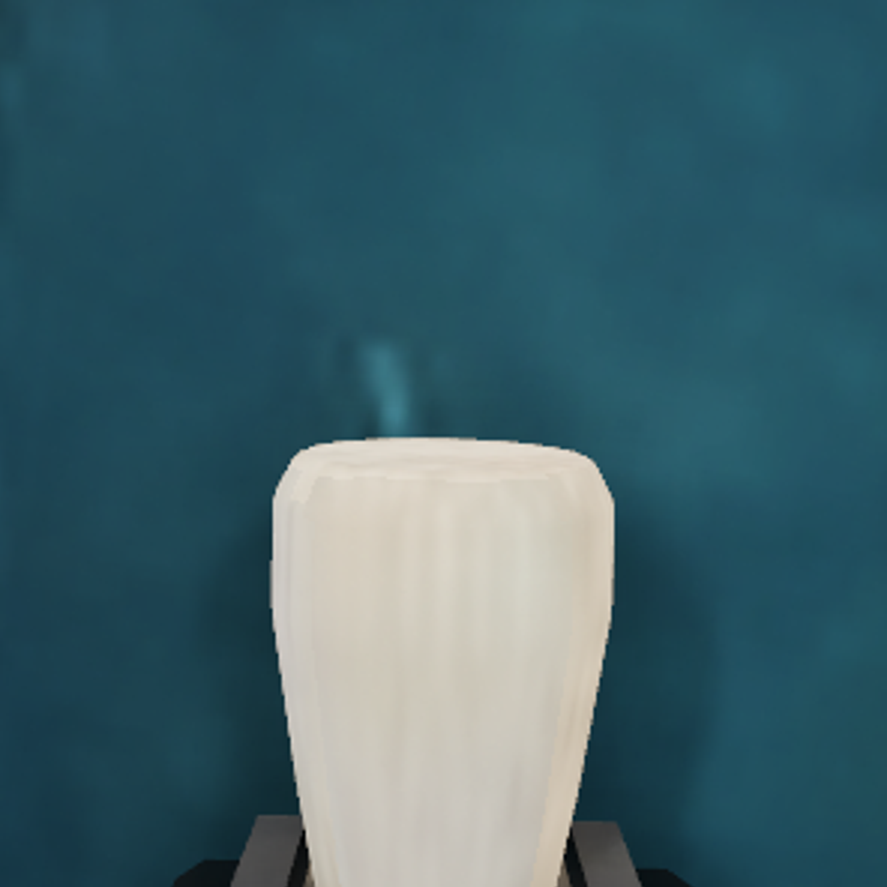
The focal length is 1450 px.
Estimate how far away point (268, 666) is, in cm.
16.0
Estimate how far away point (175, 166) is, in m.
0.15
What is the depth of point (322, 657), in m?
0.12
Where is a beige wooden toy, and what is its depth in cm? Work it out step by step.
Position in the image: (421, 789)
Endpoints: (293, 755), (584, 755)
Apparent size = 584 - 293 = 291 px
Real size ≈ 2.6 cm
Depth = focal length * real size / apparent size = 1450 * 2.6 / 291 = 13.0 cm
